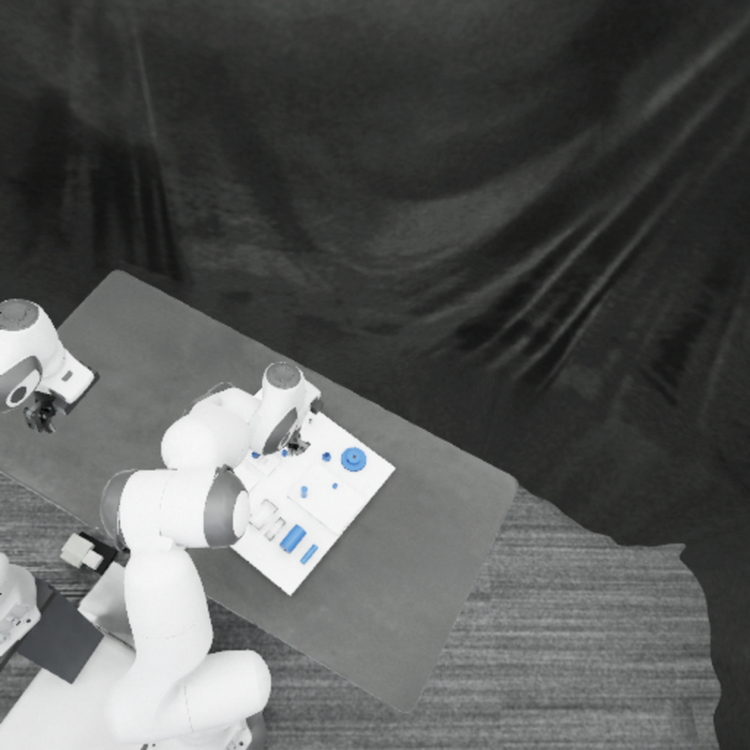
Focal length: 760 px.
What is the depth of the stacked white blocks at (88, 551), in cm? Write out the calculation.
Physical span ≈ 8.7 cm
Edge pixels: (82, 565), (95, 539)
Span in pixels = √((95 - 82)² + (565 - 539)²) = 29 px
Distance = focal length · physical span / span in pixels = 760 · 8.7 / 29 = 228.0 cm
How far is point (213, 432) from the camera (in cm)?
115.5
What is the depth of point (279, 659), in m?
2.288
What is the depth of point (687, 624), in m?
2.460
